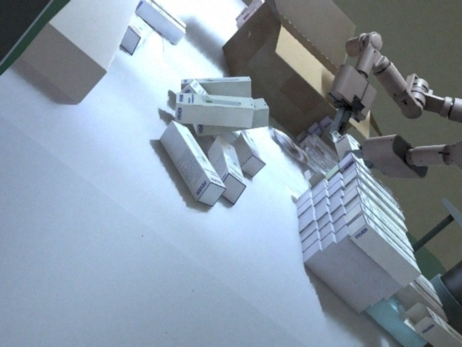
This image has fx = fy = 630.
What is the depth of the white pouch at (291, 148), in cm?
190.3
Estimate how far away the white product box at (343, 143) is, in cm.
176.4
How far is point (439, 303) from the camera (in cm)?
135.9
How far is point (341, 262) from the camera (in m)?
1.201
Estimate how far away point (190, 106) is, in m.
1.228
